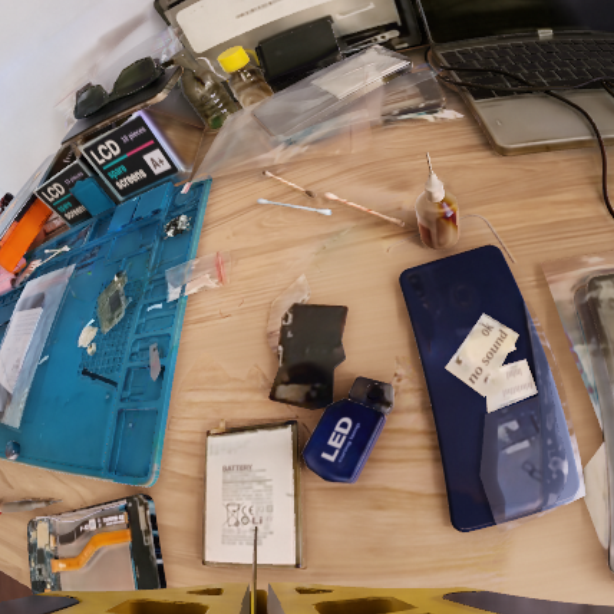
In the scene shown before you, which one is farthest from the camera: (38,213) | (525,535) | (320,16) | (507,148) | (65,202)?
(38,213)

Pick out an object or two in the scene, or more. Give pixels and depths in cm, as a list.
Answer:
- white phone battery (267,479): 19.6 cm
- blue silicone mat (108,439): 24.7 cm
- small zip bag (194,281): 29.2 cm
- plastic bag (35,320): 34.9 cm
- blue phone back cover (511,454): 16.1 cm

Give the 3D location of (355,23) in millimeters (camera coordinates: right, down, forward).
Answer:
(66, -322, 359)

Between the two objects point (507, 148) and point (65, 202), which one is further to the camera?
point (65, 202)

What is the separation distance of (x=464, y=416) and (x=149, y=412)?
0.205 meters

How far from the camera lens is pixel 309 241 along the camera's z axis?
0.917ft

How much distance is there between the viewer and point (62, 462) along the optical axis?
10.04 inches

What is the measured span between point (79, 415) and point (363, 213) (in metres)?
0.279

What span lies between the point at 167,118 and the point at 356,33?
9.31 inches

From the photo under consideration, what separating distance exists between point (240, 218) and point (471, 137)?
20.7 cm

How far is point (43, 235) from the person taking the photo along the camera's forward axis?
479 mm

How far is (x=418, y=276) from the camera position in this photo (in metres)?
0.229

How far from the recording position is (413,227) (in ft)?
0.833

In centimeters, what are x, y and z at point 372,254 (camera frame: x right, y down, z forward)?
(4.4, -3.5, 25.5)

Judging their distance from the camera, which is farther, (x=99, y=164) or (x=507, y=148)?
(x=99, y=164)

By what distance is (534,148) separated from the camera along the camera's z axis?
0.243 metres

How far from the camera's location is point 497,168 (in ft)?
0.834

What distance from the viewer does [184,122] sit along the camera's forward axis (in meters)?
0.394
